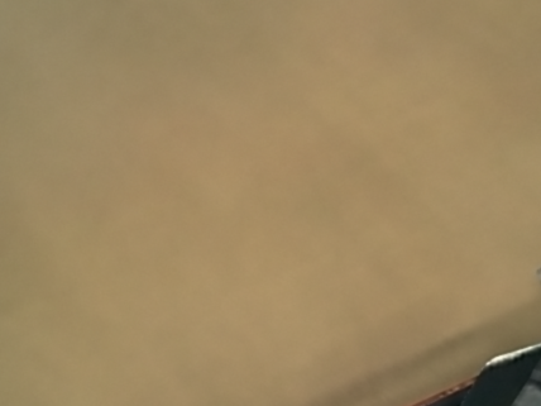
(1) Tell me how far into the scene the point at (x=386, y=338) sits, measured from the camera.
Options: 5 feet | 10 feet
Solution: 5 feet
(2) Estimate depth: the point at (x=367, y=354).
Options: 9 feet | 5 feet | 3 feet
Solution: 5 feet
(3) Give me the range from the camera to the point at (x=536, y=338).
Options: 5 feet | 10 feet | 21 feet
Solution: 5 feet
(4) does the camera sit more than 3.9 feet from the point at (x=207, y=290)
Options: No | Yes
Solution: Yes
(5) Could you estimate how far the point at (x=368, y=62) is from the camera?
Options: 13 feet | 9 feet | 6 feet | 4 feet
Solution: 6 feet
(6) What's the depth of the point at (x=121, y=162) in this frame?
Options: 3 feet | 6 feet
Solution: 6 feet
